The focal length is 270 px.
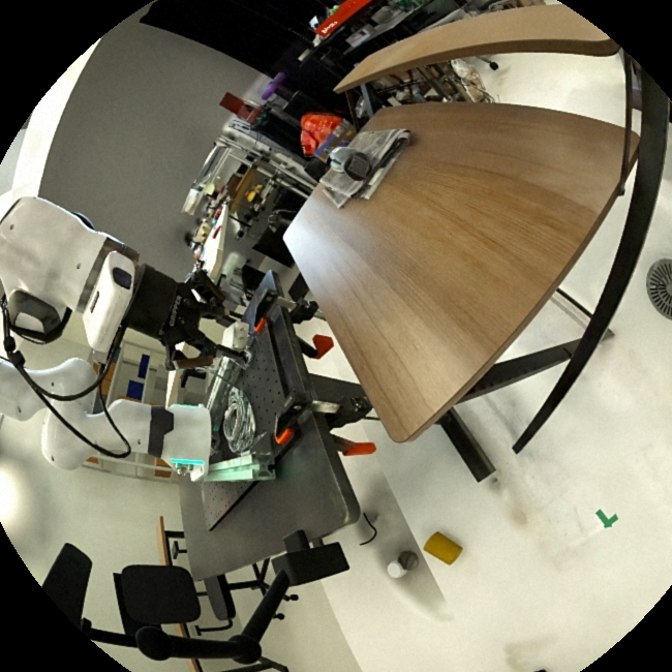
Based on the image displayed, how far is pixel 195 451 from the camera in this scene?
0.503 meters

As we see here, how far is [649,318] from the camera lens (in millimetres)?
422

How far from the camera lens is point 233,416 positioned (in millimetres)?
574

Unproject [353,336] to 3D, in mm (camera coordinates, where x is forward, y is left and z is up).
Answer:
(360, -22, -1)

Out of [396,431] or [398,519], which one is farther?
[398,519]

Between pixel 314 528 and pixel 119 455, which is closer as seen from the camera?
pixel 119 455

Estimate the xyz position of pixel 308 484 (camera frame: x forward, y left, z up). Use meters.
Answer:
(0.339, 0.041, -0.204)

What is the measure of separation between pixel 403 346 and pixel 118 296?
0.281 m

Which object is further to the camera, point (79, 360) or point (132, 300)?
point (79, 360)

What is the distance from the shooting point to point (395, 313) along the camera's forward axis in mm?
313

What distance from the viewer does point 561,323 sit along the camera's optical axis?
26.56 inches

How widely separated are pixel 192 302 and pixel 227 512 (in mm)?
515

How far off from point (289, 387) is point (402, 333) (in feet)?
0.737

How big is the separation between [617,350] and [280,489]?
95.4cm

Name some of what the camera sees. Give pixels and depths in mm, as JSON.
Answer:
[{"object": "folded grey cloth", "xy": [373, 147], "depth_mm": 447}]

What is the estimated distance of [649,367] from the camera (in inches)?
15.80

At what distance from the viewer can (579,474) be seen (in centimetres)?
49.7

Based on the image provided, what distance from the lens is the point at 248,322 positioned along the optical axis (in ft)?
2.274
